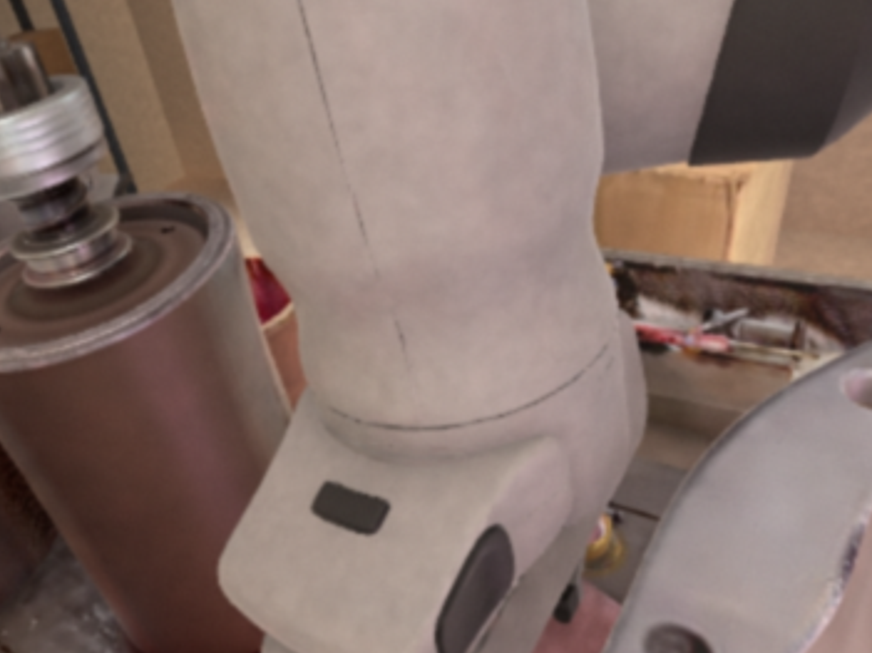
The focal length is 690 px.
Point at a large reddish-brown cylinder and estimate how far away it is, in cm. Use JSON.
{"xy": [157, 475], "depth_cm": 27.3}
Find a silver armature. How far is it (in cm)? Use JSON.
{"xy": [23, 117], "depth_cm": 22.9}
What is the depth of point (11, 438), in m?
0.267
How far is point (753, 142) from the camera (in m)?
0.191
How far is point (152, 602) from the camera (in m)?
0.319
